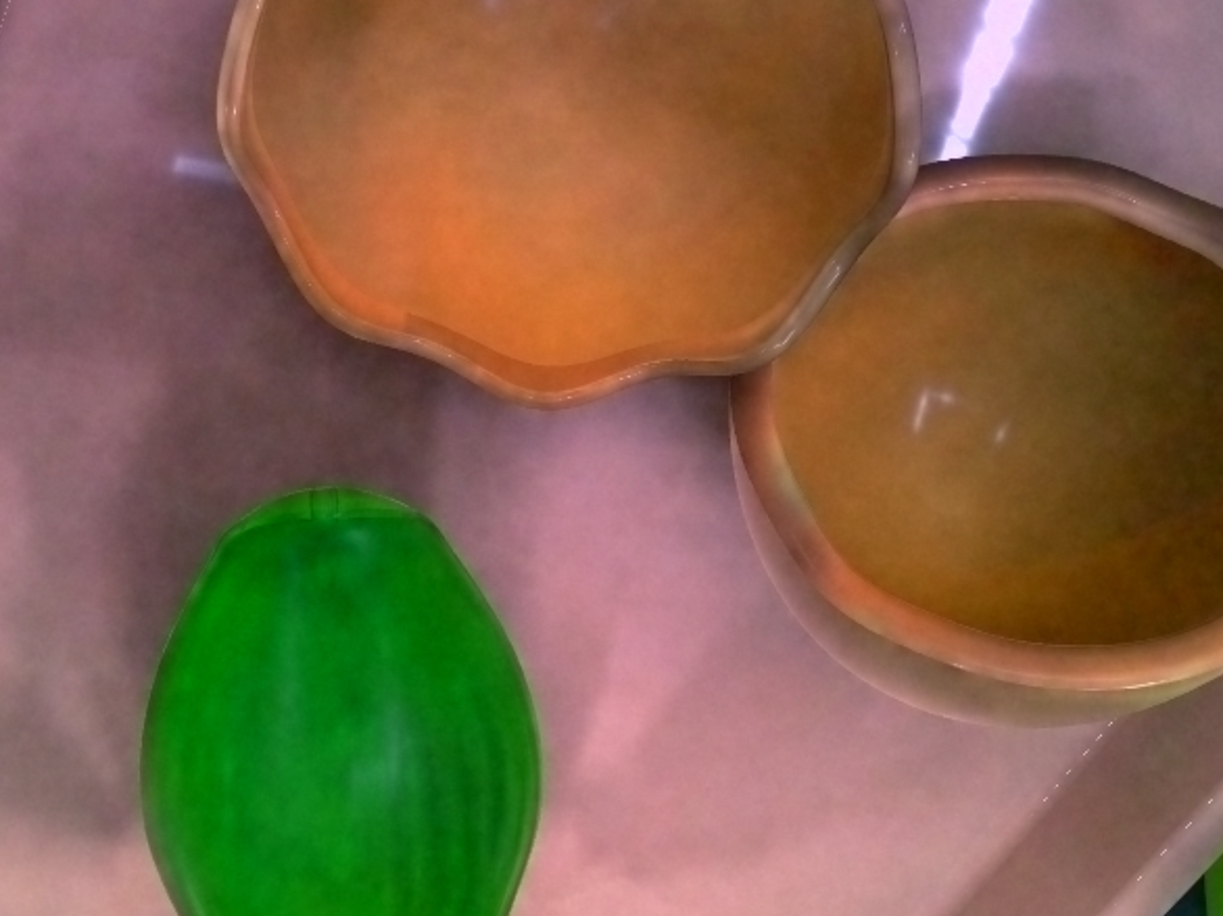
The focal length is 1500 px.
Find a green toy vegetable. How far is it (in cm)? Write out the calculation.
Location: (280, 668)
Edges: (139, 781), (542, 781)
Size in the image = 542 - 139 = 403 px
True size ~ 3.4 cm
Distance from the camera = focal length * true size / size in the image = 1500 * 3.4 / 403 = 12.7 cm
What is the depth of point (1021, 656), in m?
0.10
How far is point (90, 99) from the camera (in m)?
0.12
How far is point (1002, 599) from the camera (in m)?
0.13
